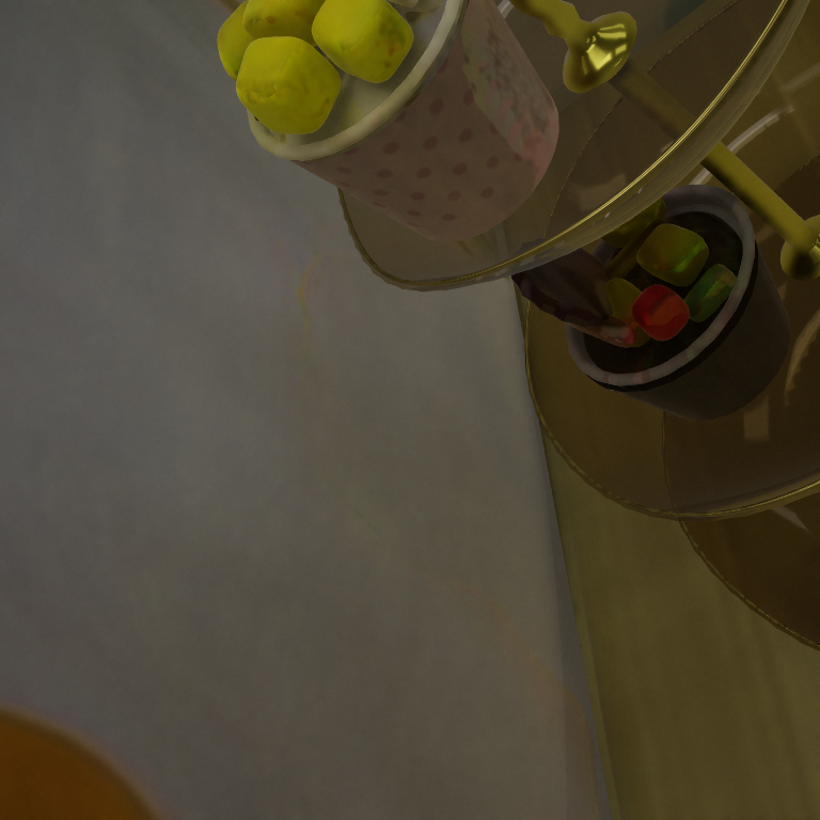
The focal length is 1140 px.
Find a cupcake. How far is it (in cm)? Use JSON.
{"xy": [368, 81], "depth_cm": 25.1}
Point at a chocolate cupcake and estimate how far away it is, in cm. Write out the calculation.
Pixel: (702, 319)
Edges: (578, 367), (766, 265)
Apparent size = sqrt((766 - 578)**2 + (367 - 265)**2) = 214 px
Physical size ~ 6.3 cm
Depth = focal length * physical size / apparent size = 1140 * 6.3 / 214 = 33.6 cm
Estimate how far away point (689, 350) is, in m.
0.319
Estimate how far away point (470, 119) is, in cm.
25.9
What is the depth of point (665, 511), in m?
0.322
